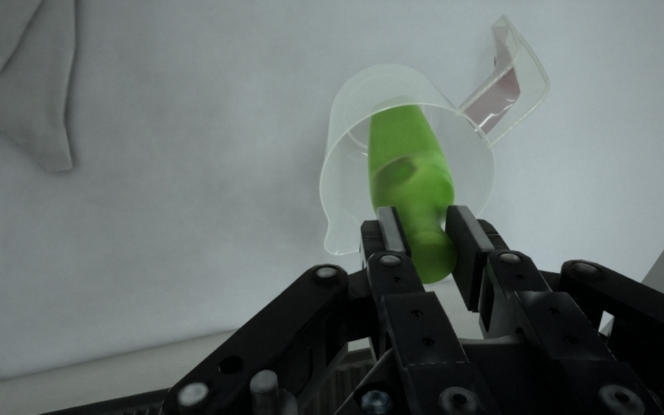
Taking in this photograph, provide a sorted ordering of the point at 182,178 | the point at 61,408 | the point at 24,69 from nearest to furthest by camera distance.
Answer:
the point at 24,69, the point at 182,178, the point at 61,408

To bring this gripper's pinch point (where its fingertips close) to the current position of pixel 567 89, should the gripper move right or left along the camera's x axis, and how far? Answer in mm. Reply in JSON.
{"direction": "right", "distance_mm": 111}

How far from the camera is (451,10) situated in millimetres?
252

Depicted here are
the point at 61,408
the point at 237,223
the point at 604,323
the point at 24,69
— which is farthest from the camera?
the point at 604,323

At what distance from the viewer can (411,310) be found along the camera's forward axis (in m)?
0.098

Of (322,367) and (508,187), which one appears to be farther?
(508,187)

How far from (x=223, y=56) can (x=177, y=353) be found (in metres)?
0.253

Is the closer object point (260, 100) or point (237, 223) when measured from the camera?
point (260, 100)

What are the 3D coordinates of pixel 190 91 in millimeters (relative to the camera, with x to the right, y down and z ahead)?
(-84, -70, 275)

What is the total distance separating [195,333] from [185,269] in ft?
0.241

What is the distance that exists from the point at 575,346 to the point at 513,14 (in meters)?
0.220

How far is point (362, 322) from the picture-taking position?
12.4cm

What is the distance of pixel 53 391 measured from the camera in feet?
1.285

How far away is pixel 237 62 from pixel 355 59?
0.223 ft

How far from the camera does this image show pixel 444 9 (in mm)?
252

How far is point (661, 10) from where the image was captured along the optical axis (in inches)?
10.03

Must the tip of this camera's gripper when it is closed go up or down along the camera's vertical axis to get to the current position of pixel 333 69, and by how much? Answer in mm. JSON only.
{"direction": "up", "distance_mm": 90}

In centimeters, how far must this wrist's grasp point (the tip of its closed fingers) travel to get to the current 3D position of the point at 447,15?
14.5

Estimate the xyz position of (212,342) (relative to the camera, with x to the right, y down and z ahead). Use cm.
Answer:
(-10.1, 11.4, 38.6)

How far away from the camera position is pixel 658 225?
1.114 ft

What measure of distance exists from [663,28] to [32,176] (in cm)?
39.8

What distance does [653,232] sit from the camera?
34.3 centimetres

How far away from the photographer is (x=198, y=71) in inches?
10.55

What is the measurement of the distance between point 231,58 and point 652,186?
296mm

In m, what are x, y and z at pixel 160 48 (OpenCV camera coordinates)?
(-0.097, -0.090, 0.260)

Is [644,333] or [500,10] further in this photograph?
[500,10]

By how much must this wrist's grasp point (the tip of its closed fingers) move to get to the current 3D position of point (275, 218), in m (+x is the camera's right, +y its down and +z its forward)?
(-0.072, -0.002, 0.155)
